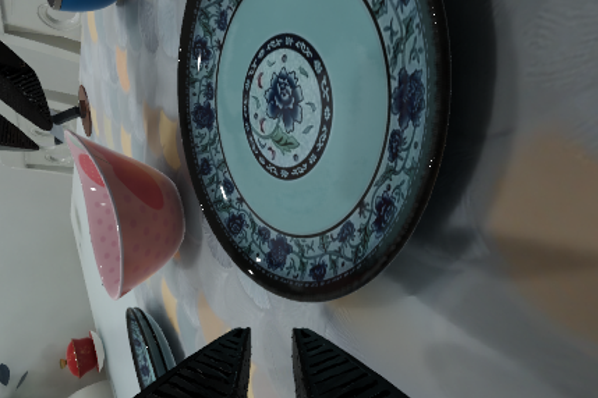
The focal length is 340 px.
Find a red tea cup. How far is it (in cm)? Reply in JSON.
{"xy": [81, 347], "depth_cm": 92.0}
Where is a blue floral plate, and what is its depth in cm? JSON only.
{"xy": [140, 341], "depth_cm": 47.7}
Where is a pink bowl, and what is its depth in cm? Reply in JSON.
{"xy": [124, 189], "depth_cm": 25.2}
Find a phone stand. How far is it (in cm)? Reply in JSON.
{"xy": [59, 117], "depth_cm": 60.9}
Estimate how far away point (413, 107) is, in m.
0.106
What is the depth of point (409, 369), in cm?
13.6
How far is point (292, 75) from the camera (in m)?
0.158
